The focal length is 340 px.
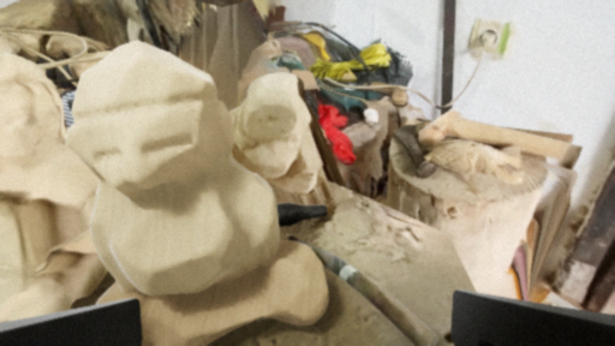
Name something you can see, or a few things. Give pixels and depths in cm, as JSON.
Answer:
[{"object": "pale figurine", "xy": [175, 244], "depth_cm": 16.6}]

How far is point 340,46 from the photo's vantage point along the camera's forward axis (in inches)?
36.37

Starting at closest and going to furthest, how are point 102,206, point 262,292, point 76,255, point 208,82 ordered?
1. point 208,82
2. point 102,206
3. point 262,292
4. point 76,255

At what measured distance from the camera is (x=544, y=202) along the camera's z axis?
60.4 centimetres

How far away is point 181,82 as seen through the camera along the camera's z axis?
0.491 feet

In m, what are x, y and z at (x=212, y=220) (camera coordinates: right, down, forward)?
(-0.047, 0.024, 0.168)

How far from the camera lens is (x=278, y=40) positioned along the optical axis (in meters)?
0.860

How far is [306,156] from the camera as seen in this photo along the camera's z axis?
34.9 cm

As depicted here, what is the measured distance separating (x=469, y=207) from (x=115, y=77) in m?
0.580

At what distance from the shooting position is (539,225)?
24.44 inches

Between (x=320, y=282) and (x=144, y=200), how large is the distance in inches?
4.46

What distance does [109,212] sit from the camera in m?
0.180

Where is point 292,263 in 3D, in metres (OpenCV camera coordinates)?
(-0.009, 0.057, 0.211)

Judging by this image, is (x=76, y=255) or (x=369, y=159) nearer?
(x=76, y=255)

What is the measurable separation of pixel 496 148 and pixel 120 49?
2.186 feet

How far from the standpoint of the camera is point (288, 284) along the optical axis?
8.12 inches

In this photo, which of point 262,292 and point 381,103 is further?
point 381,103

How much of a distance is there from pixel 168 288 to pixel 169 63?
11.4 centimetres
